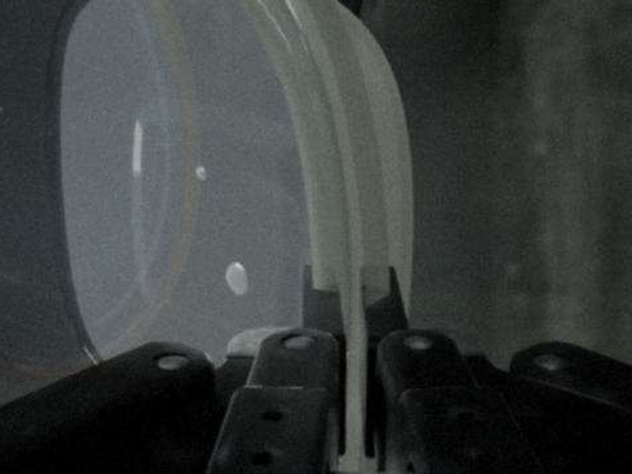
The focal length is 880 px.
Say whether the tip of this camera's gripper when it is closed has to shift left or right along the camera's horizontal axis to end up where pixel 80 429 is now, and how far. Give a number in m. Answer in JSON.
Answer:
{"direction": "left", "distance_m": 0.035}

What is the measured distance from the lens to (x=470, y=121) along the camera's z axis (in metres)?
0.364

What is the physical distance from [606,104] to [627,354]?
11.6 centimetres

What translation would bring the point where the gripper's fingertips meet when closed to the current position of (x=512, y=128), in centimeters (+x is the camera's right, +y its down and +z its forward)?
(8.1, -6.3, 21.2)

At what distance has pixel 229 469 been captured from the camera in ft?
0.289

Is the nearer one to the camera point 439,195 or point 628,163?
point 439,195

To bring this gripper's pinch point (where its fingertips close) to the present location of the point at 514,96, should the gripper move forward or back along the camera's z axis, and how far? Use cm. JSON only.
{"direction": "forward", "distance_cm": 20.9}

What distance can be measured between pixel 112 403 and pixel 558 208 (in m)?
0.320

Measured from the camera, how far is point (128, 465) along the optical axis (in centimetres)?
12.9

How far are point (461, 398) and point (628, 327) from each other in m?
0.325

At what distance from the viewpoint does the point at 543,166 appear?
1.294 feet

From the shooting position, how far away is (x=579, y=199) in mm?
396

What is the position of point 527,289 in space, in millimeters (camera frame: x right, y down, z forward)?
(99, 24, 409)

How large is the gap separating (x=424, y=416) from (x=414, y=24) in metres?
0.234

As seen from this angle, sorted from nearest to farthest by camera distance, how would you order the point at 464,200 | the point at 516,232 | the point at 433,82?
the point at 433,82
the point at 464,200
the point at 516,232

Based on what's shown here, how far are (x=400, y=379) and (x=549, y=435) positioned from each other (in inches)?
0.88

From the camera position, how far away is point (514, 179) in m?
0.393

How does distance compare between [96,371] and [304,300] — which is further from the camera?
[304,300]

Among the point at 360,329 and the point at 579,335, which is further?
the point at 579,335

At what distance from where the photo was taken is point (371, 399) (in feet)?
0.456

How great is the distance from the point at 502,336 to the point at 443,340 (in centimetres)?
29.0

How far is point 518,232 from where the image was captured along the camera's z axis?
15.77 inches

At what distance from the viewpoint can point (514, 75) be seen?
0.381m

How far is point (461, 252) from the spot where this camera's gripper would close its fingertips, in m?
0.202

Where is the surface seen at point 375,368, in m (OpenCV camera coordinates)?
(0.009, 0.020, 0.136)

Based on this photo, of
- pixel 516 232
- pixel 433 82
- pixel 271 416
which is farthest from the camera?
pixel 516 232

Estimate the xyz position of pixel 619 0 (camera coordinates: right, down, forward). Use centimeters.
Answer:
(12.7, -9.9, 36.6)
